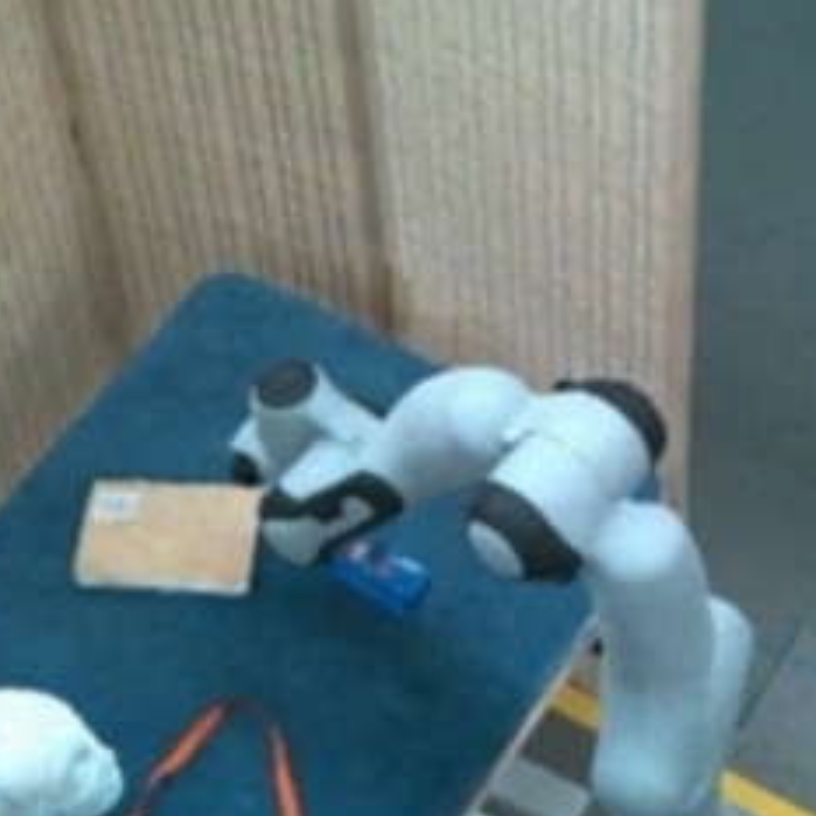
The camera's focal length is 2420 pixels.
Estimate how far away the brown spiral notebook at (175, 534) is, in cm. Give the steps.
Actual span ≈ 21.2 cm
Opposite edges: (81, 529), (254, 540)
Apparent span = √((254 − 81)² + (540 − 529)²) = 173 px
Distance = focal length × actual span ÷ apparent span = 2420 × 21.2 ÷ 173 = 296.6 cm
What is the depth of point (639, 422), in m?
2.241
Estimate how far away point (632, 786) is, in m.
2.348
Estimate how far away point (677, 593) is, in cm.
223.4
